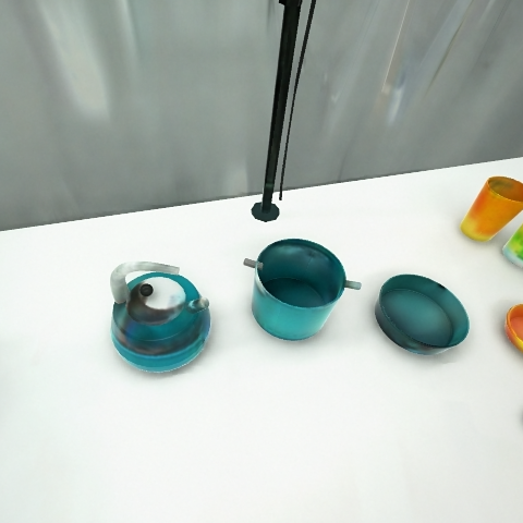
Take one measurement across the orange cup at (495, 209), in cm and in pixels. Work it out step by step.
Actual size ≈ 6.3 cm
Edges: (478, 192), (508, 222)
Apparent size = √((508 - 478)² + (222 - 192)²) = 42 px
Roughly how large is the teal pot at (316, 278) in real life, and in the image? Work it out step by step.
Actual size ≈ 12.7 cm
Edges: (256, 320), (327, 249)
Apparent size = √((327 - 256)² + (320 - 249)²) = 100 px
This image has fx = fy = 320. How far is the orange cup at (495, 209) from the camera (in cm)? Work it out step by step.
Depth = focal length × actual size / apparent size = 320 × 6.3 / 42 = 48.0 cm
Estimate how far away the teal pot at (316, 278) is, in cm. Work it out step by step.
Depth = focal length × actual size / apparent size = 320 × 12.7 / 100 = 40.6 cm
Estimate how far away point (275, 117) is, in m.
0.422
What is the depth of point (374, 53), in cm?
86.6
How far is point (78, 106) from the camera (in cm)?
83.4
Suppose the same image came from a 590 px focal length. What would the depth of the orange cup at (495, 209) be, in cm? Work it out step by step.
Depth = focal length × actual size / apparent size = 590 × 6.3 / 42 = 88.5 cm
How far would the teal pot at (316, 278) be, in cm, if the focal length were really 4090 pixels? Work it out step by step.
Depth = focal length × actual size / apparent size = 4090 × 12.7 / 100 = 519.4 cm
